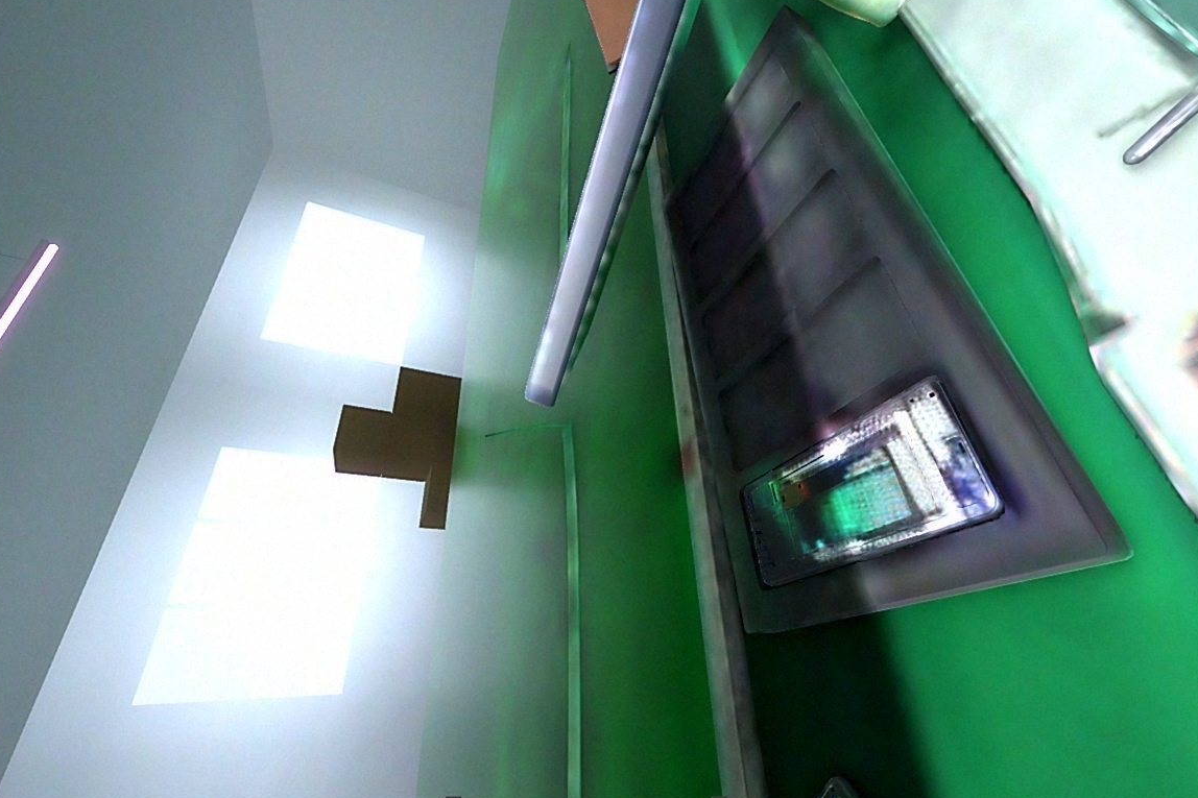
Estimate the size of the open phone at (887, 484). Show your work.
Physical span ≈ 16.3 cm
Endpoints: (756, 550), (973, 442)
Span in the image = sqrt((973 - 756)^2 + (550 - 442)^2) = 242 px
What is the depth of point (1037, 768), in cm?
22.1
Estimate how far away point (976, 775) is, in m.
0.242
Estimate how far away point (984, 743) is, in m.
0.241
